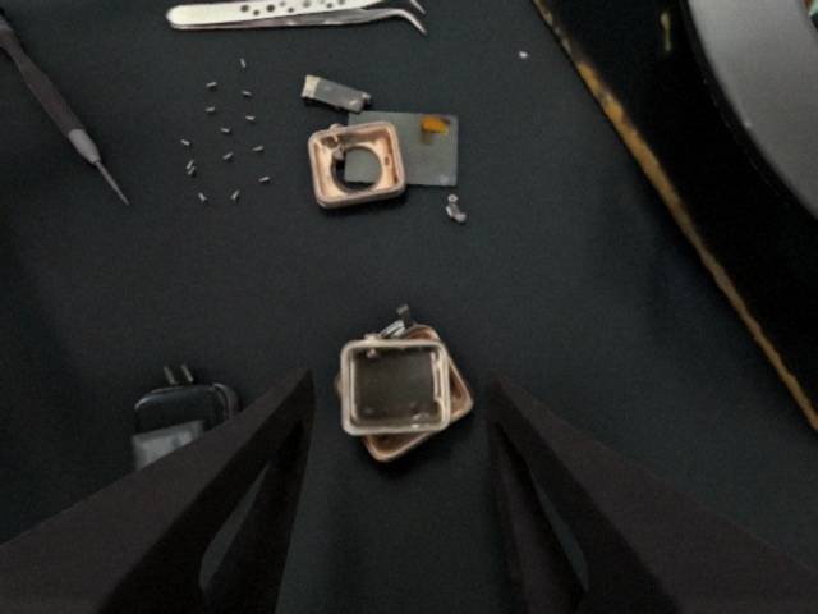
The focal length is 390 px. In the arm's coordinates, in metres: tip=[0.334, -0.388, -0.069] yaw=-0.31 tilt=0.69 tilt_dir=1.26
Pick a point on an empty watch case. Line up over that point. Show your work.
Empty watch case: at (410, 376)
Going straight down, the gripper lands at: (400, 383)
Offset right in the picture ≈ 0.004 m
Offset up in the picture ≈ 0.003 m
Picture right, in the arm's axes = (cos(yaw), sin(yaw)) = (cos(-0.31), sin(-0.31)) = (0.952, -0.305)
Picture up, in the arm's axes = (-sin(yaw), cos(yaw)) = (0.305, 0.952)
Move = offset right * picture right + offset up * picture up = 0.004 * (0.952, -0.305) + 0.003 * (0.305, 0.952) = (0.005, 0.002) m
Goal = tip + move = (0.334, -0.388) + (0.005, 0.002) = (0.339, -0.386) m
Length of the move = sqrt(0.005^2 + 0.002^2) = 0.005 m
Lined up to begin with (within 0.02 m)? 0.005 < 0.02, so yes
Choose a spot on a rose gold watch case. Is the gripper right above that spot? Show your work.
Rose gold watch case: at (321, 146)
Going straight down, the gripper lands at: (400, 383)
Offset right in the picture ≈ -0.037 m
Offset up in the picture ≈ 0.103 m
Picture right, in the arm's axes = (cos(yaw), sin(yaw)) = (cos(-0.31), sin(-0.31)) = (0.952, -0.305)
Picture up, in the arm's axes = (-sin(yaw), cos(yaw)) = (0.305, 0.952)
Move = offset right * picture right + offset up * picture up = -0.037 * (0.952, -0.305) + 0.103 * (0.305, 0.952) = (-0.004, 0.109) m
Goal = tip + move = (0.334, -0.388) + (-0.004, 0.109) = (0.330, -0.279) m
Length of the move = sqrt((-0.004)^2 + 0.109^2) = 0.109 m
Lined up (within 0.02 m)? 0.109 >= 0.02, so no
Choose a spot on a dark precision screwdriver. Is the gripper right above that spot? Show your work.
Dark precision screwdriver: at (87, 147)
Going straight down, the gripper lands at: (400, 383)
Offset right in the picture ≈ -0.136 m
Offset up in the picture ≈ 0.097 m
Picture right, in the arm's axes = (cos(yaw), sin(yaw)) = (cos(-0.31), sin(-0.31)) = (0.952, -0.305)
Picture up, in the arm's axes = (-sin(yaw), cos(yaw)) = (0.305, 0.952)
Move = offset right * picture right + offset up * picture up = -0.136 * (0.952, -0.305) + 0.097 * (0.305, 0.952) = (-0.100, 0.134) m
Goal = tip + move = (0.334, -0.388) + (-0.100, 0.134) = (0.234, -0.254) m
Length of the move = sqrt((-0.100)^2 + 0.134^2) = 0.167 m
Lined up (within 0.02 m)? 0.167 >= 0.02, so no
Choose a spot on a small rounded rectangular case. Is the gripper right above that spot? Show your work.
Small rounded rectangular case: at (173, 377)
Going straight down, the gripper lands at: (400, 383)
Offset right in the picture ≈ -0.089 m
Offset up in the picture ≈ 0.001 m
Picture right, in the arm's axes = (cos(yaw), sin(yaw)) = (cos(-0.31), sin(-0.31)) = (0.952, -0.305)
Picture up, in the arm's axes = (-sin(yaw), cos(yaw)) = (0.305, 0.952)
Move = offset right * picture right + offset up * picture up = -0.089 * (0.952, -0.305) + 0.001 * (0.305, 0.952) = (-0.084, 0.028) m
Goal = tip + move = (0.334, -0.388) + (-0.084, 0.028) = (0.250, -0.360) m
Length of the move = sqrt((-0.084)^2 + 0.028^2) = 0.089 m
Lined up (within 0.02 m)? 0.089 >= 0.02, so no
